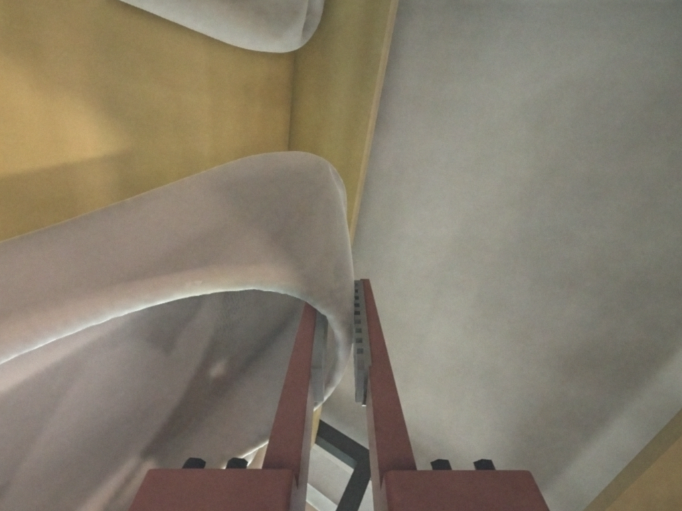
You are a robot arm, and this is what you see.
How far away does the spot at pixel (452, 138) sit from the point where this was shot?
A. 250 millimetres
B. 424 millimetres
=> A.
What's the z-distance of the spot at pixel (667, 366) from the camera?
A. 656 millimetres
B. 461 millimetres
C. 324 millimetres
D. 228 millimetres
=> D.
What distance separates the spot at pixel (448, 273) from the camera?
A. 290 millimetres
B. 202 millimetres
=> A.
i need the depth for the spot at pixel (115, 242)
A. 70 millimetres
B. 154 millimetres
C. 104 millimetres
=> A.
